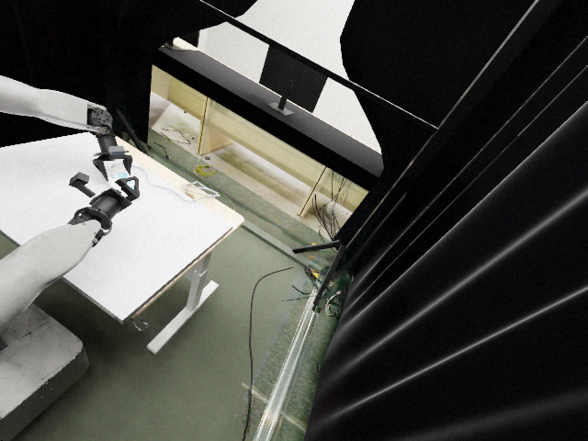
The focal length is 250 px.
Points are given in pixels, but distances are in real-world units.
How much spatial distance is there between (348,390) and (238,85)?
233.2cm

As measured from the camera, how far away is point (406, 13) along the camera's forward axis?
1.266 m

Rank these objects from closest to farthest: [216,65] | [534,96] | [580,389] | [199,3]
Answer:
[580,389] < [534,96] < [199,3] < [216,65]

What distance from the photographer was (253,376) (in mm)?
1273

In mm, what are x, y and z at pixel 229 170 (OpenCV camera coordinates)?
(-662, -512, 2547)

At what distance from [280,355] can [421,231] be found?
3.358 feet

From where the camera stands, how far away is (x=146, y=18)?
162.2 centimetres

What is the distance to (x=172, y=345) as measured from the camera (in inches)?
48.60

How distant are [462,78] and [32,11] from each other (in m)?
2.414

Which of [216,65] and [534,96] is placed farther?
[216,65]

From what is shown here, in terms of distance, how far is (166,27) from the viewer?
1.605 metres

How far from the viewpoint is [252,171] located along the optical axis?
270.3 centimetres

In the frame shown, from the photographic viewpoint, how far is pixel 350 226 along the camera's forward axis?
79.87 inches

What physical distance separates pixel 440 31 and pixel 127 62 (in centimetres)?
205.0

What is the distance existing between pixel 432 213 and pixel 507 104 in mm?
571

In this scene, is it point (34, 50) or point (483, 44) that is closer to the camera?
point (483, 44)

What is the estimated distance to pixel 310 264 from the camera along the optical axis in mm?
1967

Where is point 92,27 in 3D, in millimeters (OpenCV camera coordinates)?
(-1384, -1327, 1710)

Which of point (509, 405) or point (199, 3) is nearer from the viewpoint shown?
point (509, 405)

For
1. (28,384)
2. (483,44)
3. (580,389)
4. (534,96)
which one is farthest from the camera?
(483,44)

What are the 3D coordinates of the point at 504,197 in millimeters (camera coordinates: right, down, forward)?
(630, -67, 745)

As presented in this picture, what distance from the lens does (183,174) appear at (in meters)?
2.227

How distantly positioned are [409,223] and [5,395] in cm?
183.3
